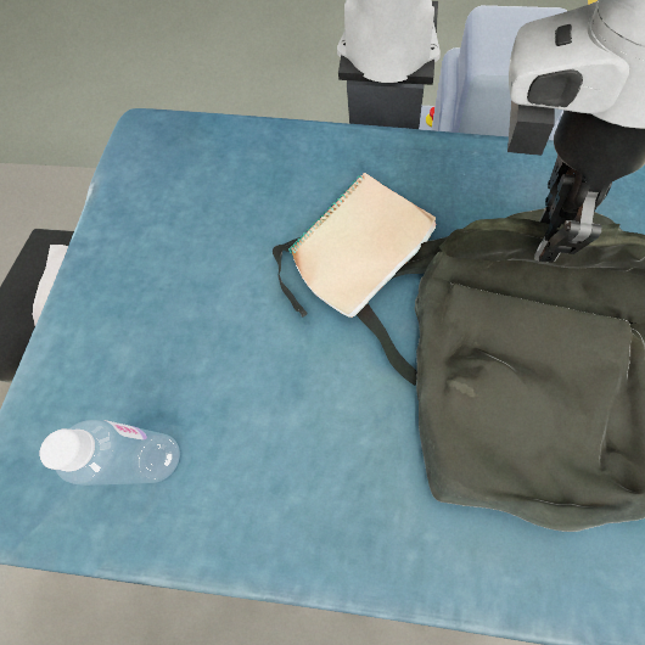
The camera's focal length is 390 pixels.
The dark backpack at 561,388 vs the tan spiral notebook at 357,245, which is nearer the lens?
Closer: the dark backpack

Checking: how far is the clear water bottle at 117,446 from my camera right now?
The depth is 386 millimetres.

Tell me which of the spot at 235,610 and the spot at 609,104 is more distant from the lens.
The spot at 235,610 is the farther one.

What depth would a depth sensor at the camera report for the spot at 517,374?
Roughly 451 millimetres.

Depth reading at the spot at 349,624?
I'd estimate 1064 millimetres.

